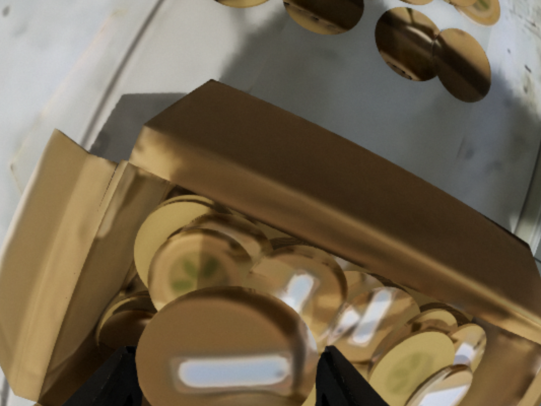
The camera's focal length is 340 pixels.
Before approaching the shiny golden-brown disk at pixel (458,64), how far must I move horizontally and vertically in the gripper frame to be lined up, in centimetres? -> right: 15.4; up: 8.2
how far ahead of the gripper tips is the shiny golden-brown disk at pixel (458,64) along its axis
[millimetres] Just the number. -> 148
